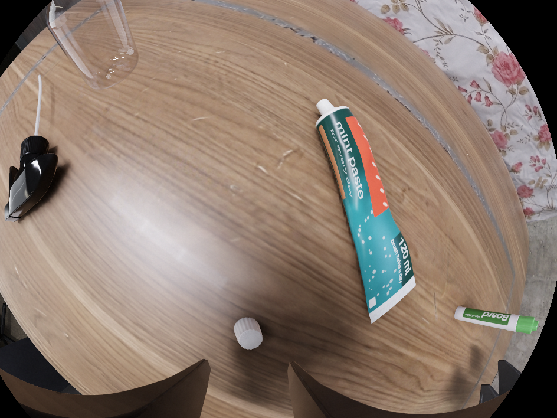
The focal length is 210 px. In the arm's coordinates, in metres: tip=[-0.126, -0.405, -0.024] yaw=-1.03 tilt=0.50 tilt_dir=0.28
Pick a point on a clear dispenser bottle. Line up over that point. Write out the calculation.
Clear dispenser bottle: at (105, 47)
Where the gripper would land: (244, 341)
Gap right in the image ≈ -0.118 m
Gap up in the image ≈ 0.214 m
Image right, in the arm's axes = (cos(yaw), sin(yaw)) = (cos(-1.03), sin(-1.03)) = (0.515, -0.857)
Image up, in the arm's axes = (-sin(yaw), cos(yaw)) = (0.857, 0.515)
Move = gap right × image right + gap up × image up = -0.118 × (0.515, -0.857) + 0.214 × (0.857, 0.515) = (0.123, 0.211) m
Target = tip + move = (-0.126, -0.405) + (0.123, 0.211) = (-0.003, -0.194) m
Distance to move = √(0.123² + 0.211²) = 0.244 m
Lined up already (within 0.02 m)? 0.244 ≥ 0.02, so no
